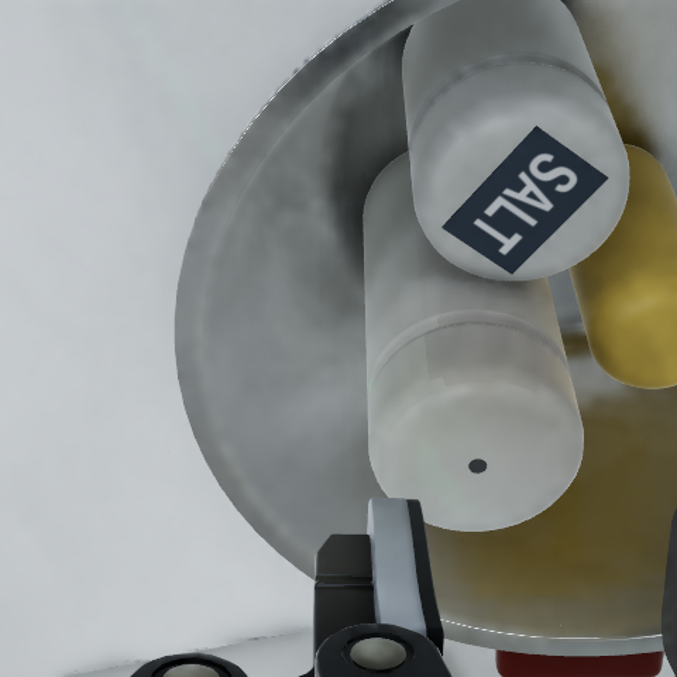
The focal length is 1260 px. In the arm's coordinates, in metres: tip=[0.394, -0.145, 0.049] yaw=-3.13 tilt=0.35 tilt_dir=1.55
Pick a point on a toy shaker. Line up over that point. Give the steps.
Toy shaker: at (535, 181)
Spot straight below the gripper: (486, 278)
Offset right in the image ≈ 0.005 m
Offset up in the image ≈ 0.022 m
Image right, in the arm's axes = (cos(yaw), sin(yaw)) = (cos(-3.13), sin(-3.13)) = (-1.000, -0.012)
Image up, in the arm's axes = (-sin(yaw), cos(yaw)) = (0.012, -1.000)
Move = offset right * image right + offset up * image up = 0.005 * (-1.000, -0.012) + 0.022 * (0.012, -1.000) = (-0.005, -0.022) m
Goal = tip + move = (0.394, -0.145) + (-0.005, -0.022) = (0.389, -0.167) m
Distance to move = sqrt((-0.005)^2 + (-0.022)^2) = 0.023 m
Lined up to begin with (within 0.02 m)? 0.023 >= 0.02, so no
